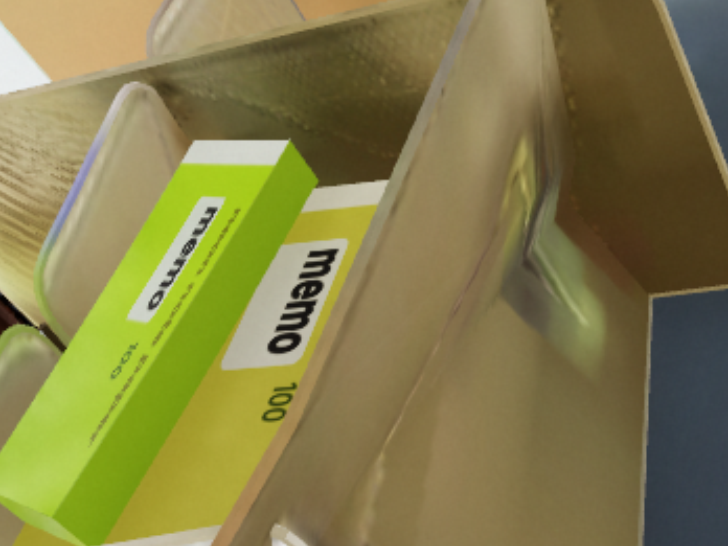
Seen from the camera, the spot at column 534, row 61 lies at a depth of 8.0 inches.
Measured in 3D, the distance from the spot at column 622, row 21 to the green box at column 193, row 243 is 3.1 inches.
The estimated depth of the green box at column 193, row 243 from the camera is 8.2 inches.
